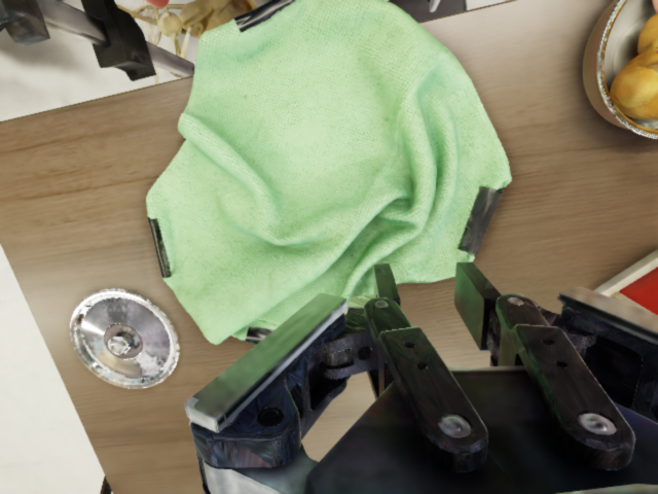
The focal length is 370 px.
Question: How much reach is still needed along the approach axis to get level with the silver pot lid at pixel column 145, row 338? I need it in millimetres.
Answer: 114 millimetres.

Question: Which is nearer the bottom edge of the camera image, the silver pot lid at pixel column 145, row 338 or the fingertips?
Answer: The silver pot lid at pixel column 145, row 338.

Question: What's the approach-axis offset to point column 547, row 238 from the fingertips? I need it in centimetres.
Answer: 10.8 centimetres.

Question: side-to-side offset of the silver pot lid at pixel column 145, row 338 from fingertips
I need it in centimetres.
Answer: Left 20.6 centimetres.

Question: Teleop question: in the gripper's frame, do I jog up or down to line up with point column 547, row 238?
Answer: Down.

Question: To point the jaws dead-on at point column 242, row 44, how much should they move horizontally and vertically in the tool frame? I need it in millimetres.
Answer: Left 104 millimetres; up 117 millimetres.

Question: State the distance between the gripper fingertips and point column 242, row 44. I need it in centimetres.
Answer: 19.0 centimetres.

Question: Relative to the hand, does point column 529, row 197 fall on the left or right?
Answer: Right.

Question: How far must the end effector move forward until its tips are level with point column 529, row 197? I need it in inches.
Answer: 4.3 inches.

